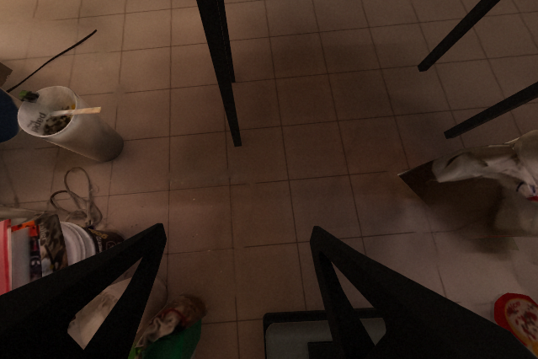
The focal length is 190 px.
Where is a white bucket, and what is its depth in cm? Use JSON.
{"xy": [77, 127], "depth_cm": 75.0}
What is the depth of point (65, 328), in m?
0.05
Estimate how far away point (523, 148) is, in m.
0.65
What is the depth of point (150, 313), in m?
0.72
